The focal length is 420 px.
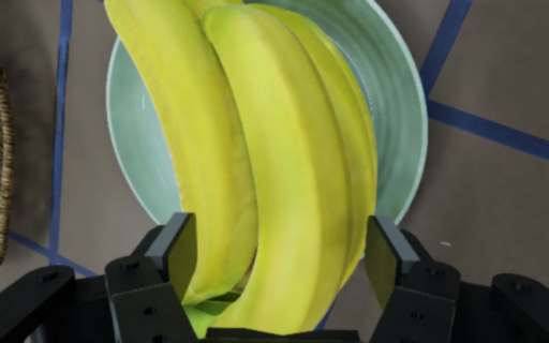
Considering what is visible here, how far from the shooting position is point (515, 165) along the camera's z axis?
23.1cm

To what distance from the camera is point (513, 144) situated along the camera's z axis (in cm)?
22.8

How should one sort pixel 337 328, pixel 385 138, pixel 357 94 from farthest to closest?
pixel 337 328 > pixel 385 138 > pixel 357 94

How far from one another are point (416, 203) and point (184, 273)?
168 millimetres

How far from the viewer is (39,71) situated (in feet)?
1.042

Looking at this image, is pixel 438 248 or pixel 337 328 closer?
pixel 438 248

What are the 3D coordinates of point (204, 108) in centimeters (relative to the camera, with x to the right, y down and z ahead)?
(-3.0, -2.7, 17.9)

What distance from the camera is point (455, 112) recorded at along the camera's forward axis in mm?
232

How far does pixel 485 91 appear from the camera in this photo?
0.224 m

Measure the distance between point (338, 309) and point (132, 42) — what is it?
22.3cm

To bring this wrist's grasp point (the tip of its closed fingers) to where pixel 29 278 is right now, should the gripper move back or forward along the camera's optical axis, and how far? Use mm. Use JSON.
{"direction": "back", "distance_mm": 51}

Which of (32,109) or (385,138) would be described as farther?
(32,109)

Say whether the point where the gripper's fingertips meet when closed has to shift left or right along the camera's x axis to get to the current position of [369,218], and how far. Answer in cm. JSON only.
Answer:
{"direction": "right", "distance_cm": 3.1}

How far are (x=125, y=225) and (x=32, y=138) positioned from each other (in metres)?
0.105

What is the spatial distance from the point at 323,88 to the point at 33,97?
0.265 metres

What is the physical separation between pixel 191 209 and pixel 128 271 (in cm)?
8.5

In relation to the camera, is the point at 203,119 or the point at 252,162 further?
the point at 203,119

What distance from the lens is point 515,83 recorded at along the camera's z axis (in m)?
0.218

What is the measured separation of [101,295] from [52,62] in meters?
0.266

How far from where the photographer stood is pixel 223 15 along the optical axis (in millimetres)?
171

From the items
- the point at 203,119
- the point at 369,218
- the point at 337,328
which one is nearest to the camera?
the point at 369,218

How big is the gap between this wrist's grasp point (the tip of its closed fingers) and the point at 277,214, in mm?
9

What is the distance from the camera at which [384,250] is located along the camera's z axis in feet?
0.418

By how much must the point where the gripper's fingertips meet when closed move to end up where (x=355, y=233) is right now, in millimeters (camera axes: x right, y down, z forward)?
(33, 2, 32)

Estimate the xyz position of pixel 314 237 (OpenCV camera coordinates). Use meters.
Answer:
(0.014, 0.024, 0.150)

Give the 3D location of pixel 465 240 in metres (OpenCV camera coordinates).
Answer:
(0.116, 0.042, 0.255)

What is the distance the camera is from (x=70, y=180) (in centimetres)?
34.6
